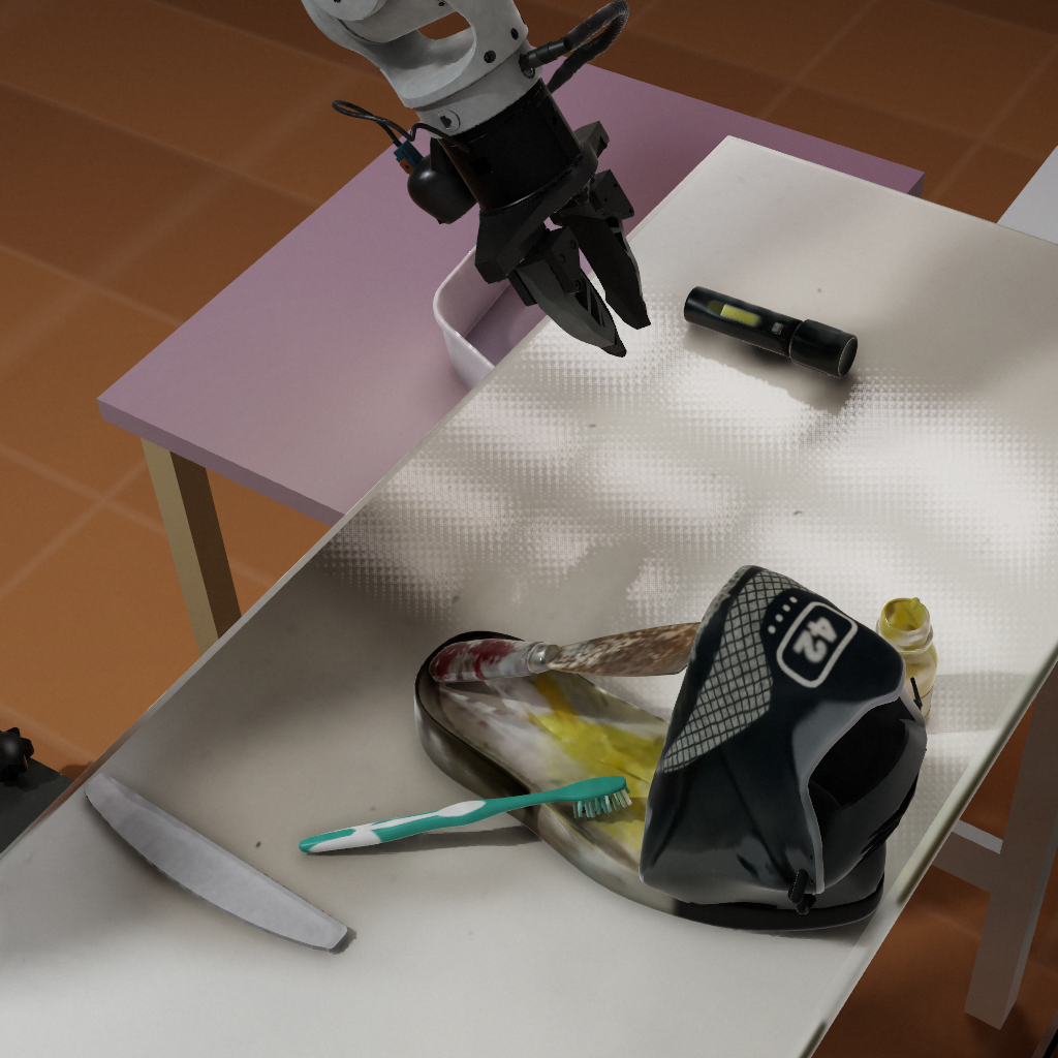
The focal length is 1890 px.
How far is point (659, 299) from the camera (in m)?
1.338
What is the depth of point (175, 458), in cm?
172.3
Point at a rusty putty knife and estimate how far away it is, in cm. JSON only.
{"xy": [475, 661], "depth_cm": 103.1}
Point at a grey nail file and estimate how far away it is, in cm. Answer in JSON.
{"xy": [207, 874], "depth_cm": 101.8}
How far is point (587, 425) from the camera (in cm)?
125.2
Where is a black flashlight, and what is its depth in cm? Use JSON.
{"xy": [803, 345], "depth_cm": 125.8}
